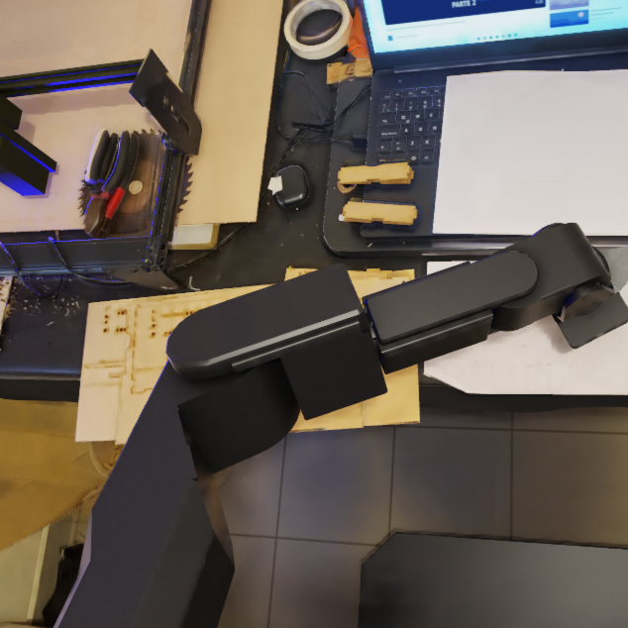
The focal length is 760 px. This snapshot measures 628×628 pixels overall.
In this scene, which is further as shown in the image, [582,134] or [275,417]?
[582,134]

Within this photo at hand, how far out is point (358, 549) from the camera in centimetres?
165.7

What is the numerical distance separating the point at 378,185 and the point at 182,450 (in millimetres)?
500

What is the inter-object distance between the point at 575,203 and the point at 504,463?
87.4cm

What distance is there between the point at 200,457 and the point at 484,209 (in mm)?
470

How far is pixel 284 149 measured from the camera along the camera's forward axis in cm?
105.2

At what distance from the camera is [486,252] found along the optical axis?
908 mm

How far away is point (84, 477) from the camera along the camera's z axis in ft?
5.810

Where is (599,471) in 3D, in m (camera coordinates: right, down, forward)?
(0.588, 0.323, 1.545)

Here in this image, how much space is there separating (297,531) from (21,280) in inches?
36.78

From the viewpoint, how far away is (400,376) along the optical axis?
906 millimetres

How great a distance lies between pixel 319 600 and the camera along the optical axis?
65.06 inches

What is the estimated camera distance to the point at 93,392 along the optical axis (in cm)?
103.4

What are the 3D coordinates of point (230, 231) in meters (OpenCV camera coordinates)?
(-0.113, -0.113, 1.042)

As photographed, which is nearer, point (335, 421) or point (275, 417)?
point (275, 417)

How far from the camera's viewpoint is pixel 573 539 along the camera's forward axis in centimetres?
152.6

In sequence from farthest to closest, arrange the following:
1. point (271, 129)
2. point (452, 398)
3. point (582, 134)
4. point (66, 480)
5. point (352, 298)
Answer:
1. point (66, 480)
2. point (271, 129)
3. point (452, 398)
4. point (582, 134)
5. point (352, 298)
